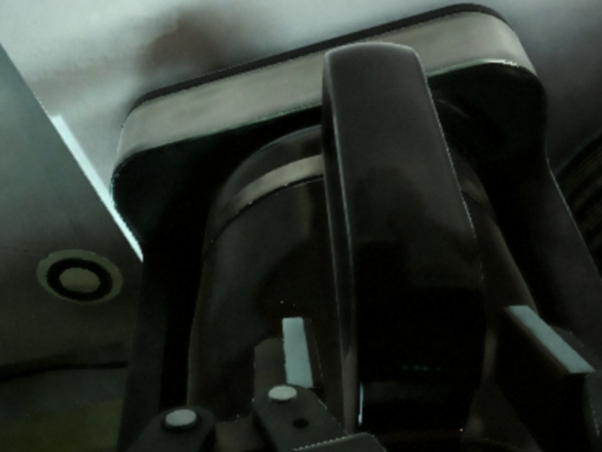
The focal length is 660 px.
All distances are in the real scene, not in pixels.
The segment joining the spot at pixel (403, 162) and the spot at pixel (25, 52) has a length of 0.218 meters.
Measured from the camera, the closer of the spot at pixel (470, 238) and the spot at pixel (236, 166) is the spot at pixel (470, 238).
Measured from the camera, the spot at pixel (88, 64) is 0.318 meters away.
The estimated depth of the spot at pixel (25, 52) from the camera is 0.311 meters.
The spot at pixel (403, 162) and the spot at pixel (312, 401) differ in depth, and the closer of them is the spot at pixel (312, 401).
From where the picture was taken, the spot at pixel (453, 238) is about 0.159 meters away.
